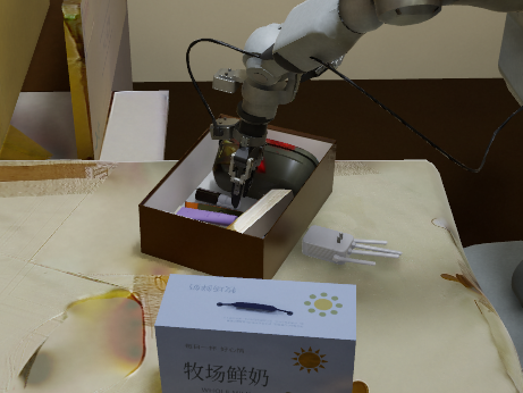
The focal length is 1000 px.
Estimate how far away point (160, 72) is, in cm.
351.3
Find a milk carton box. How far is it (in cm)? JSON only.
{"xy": [235, 339], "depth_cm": 138.5}
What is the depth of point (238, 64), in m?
3.479
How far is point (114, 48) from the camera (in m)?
2.531
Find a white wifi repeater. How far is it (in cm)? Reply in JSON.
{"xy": [337, 241], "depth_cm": 180.2}
